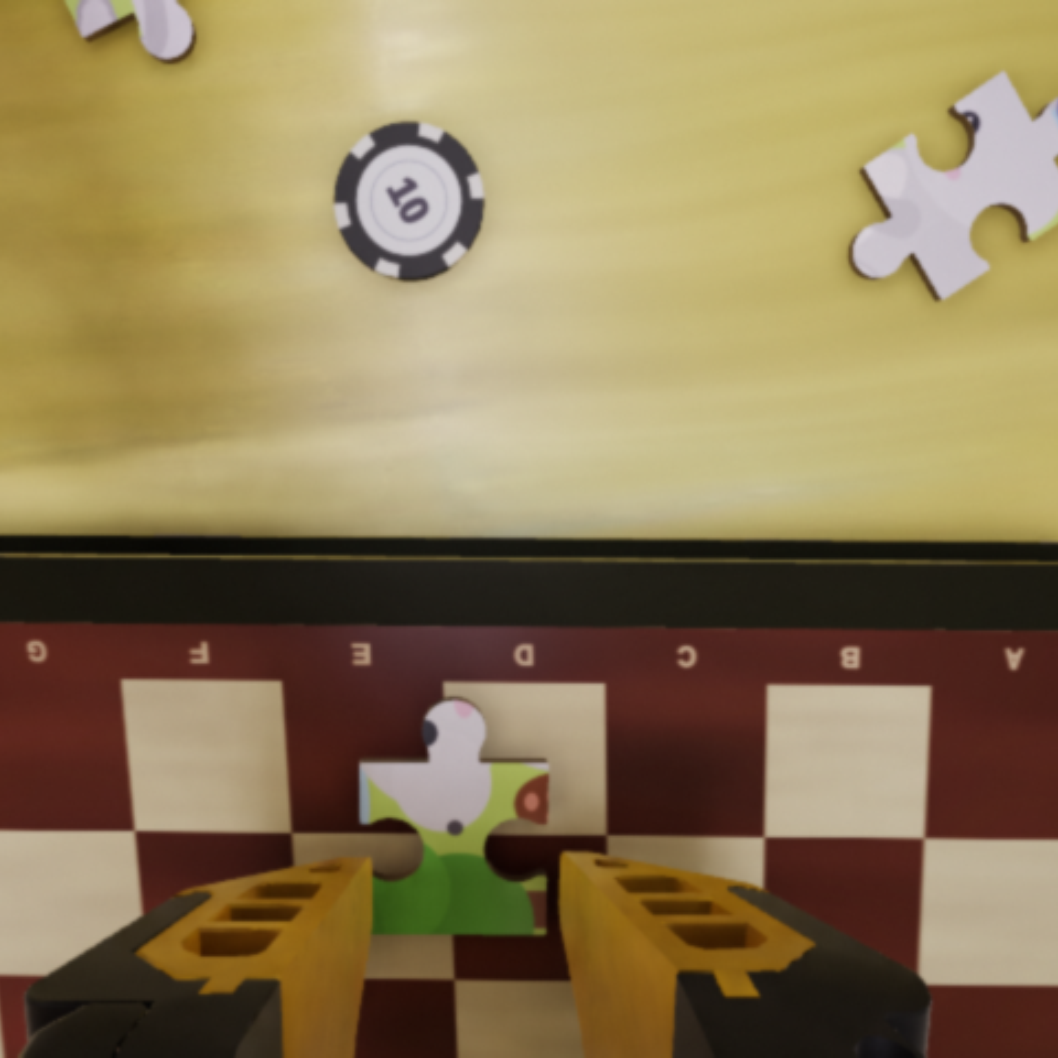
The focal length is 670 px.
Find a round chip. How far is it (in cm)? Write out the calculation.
Position in the image: (419, 234)
Edges: (373, 130), (445, 272)
Span in pixels = √((445 - 373)² + (272 - 130)²) = 159 px
Actual span ≈ 4.1 cm
Distance = focal length × actual span / span in pixels = 670 × 4.1 / 159 = 17.3 cm
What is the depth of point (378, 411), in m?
0.188
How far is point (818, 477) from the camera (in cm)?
18.9
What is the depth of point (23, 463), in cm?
19.0
